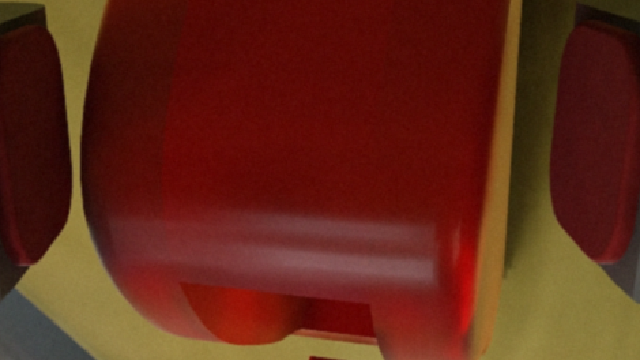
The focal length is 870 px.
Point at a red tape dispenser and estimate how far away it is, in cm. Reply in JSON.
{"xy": [217, 153], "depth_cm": 11.8}
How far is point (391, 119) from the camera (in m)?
0.112
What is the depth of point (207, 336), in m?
0.150
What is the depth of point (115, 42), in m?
0.124
